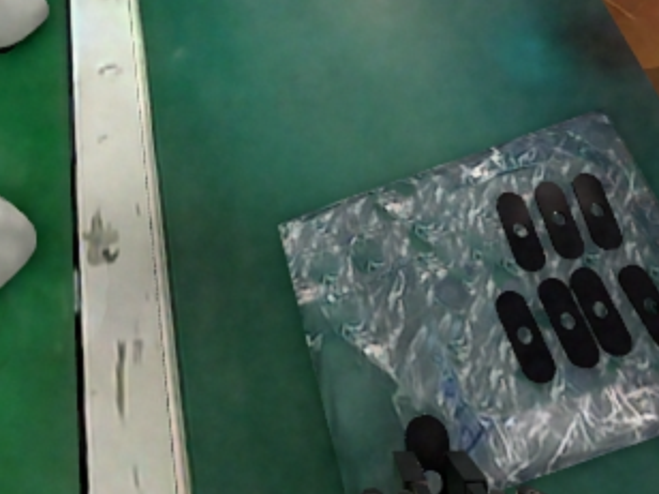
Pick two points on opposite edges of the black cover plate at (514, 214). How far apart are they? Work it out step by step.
True size ≈ 4.2 cm
Opposite edges: (504, 192), (535, 271)
Apparent size = √((535 − 504)² + (271 − 192)²) = 85 px
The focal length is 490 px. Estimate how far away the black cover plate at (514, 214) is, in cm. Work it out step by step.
Distance = focal length × true size / apparent size = 490 × 4.2 / 85 = 24.2 cm
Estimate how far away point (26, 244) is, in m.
0.243
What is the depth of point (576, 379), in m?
0.223
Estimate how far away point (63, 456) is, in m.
0.216
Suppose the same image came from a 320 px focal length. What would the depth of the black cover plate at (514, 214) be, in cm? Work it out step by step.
Distance = focal length × true size / apparent size = 320 × 4.2 / 85 = 15.8 cm
